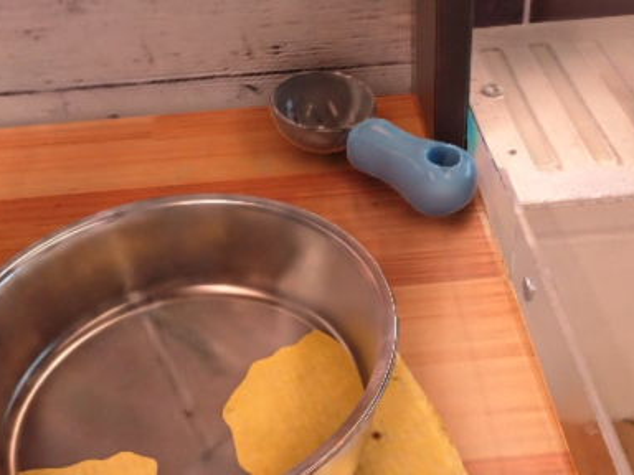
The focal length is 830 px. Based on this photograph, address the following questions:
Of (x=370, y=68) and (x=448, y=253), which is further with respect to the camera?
(x=370, y=68)

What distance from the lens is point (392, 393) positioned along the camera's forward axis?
19.1 centimetres

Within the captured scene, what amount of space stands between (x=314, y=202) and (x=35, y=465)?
118mm

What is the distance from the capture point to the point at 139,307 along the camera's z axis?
8.72 inches

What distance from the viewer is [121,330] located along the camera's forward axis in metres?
0.22

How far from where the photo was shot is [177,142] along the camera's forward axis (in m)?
0.30

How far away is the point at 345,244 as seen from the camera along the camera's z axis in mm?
193

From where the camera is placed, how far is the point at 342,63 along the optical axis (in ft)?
1.00

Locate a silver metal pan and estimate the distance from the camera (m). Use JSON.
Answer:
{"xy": [165, 282], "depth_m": 0.223}

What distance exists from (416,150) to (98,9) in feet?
0.41

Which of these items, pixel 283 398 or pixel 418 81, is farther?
pixel 418 81

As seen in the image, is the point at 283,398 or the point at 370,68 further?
the point at 370,68

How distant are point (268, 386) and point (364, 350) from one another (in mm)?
24

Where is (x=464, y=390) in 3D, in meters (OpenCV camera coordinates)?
(0.036, 0.037, 0.199)

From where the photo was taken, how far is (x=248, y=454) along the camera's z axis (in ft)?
0.60

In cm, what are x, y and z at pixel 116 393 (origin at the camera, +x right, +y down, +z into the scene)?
(-4.8, 3.7, 19.9)

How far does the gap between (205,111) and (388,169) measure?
91mm

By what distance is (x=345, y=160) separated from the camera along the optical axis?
281 millimetres
